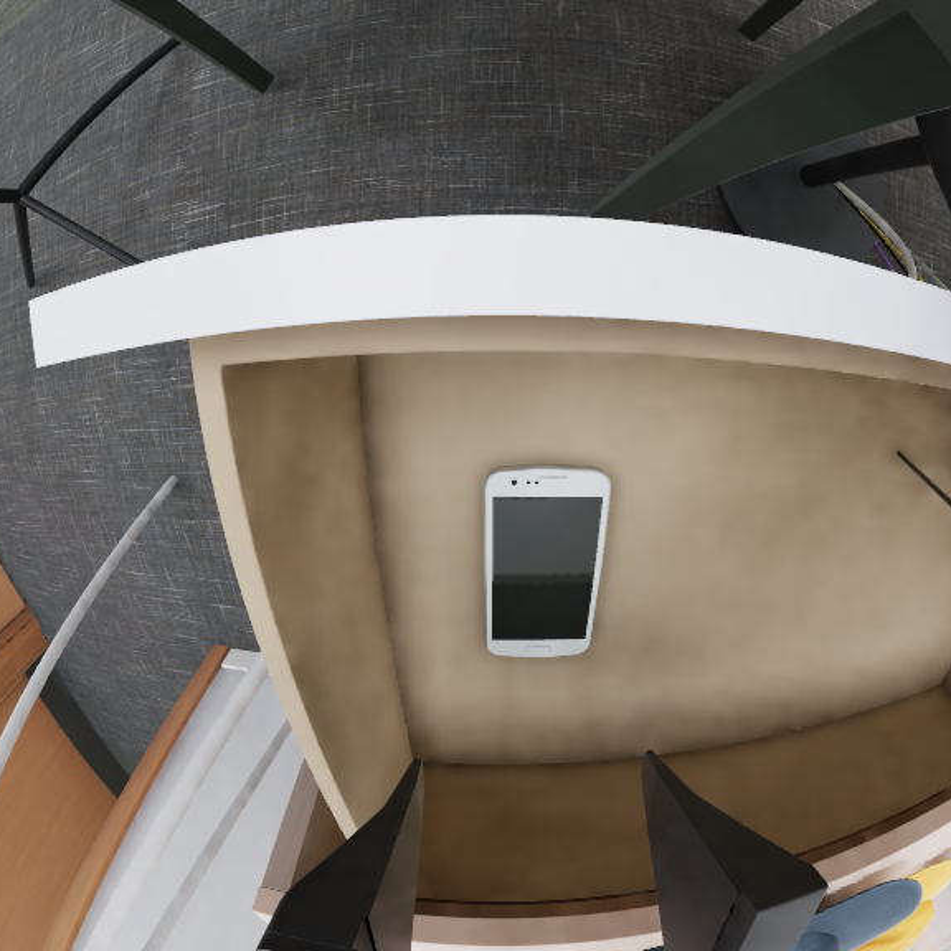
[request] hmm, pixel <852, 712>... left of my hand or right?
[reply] right
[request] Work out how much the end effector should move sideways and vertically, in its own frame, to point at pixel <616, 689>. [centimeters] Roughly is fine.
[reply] 8 centimeters to the right, then 6 centimeters down
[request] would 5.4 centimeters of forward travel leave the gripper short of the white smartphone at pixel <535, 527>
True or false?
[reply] true
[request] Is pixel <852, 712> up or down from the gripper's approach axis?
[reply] down
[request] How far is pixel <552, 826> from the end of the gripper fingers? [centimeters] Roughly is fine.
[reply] approx. 23 centimeters
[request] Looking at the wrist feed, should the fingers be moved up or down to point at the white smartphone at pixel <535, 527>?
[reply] up
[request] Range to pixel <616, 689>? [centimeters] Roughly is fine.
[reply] approx. 31 centimeters
